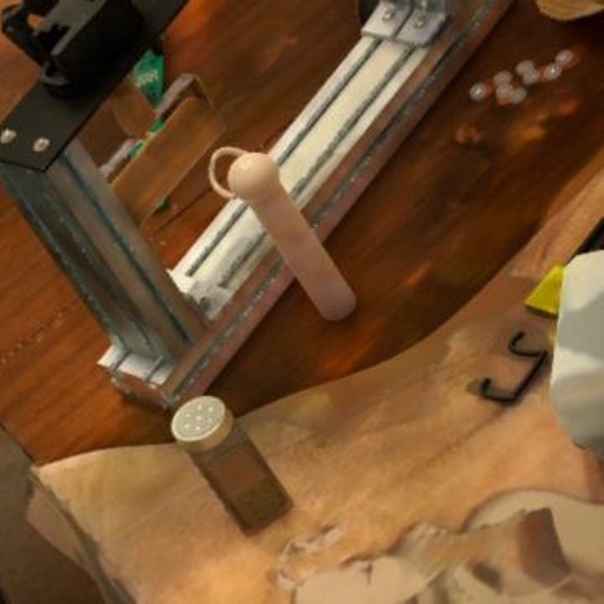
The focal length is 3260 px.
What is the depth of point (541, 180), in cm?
255.7
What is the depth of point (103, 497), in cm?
256.1
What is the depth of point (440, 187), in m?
2.612
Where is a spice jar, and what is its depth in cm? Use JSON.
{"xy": [235, 468], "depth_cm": 241.1}
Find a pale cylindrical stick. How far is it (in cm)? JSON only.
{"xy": [321, 286], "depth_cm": 253.8}
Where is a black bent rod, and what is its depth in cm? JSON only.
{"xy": [507, 398], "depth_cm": 240.4}
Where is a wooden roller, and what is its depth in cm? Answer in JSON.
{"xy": [190, 145], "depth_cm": 254.9}
